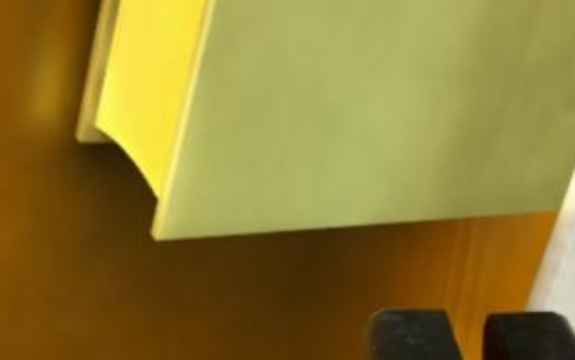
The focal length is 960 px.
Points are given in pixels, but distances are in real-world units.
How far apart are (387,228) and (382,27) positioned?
0.128 meters

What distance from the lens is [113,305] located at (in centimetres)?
22.1

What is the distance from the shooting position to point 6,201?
0.193m

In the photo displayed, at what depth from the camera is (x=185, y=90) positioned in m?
0.171

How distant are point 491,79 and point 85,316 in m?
0.106

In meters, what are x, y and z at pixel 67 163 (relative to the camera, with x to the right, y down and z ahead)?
(-0.046, -0.003, 0.202)

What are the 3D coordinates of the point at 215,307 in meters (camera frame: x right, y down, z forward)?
(-0.019, 0.033, 0.252)

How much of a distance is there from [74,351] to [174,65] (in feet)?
0.246

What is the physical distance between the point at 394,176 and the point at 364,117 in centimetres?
2.0

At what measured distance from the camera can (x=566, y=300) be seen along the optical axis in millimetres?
202

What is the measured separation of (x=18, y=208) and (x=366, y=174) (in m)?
0.073

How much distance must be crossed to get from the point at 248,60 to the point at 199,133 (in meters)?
0.016

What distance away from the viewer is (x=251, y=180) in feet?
0.614

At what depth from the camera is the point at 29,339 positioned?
0.668 feet

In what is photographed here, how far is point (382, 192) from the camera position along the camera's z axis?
0.213 metres

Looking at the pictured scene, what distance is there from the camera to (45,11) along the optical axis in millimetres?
185

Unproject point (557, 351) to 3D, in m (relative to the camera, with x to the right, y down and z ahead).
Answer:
(0.020, 0.013, 0.072)

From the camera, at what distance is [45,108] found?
193 mm

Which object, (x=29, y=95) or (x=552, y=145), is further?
(x=552, y=145)
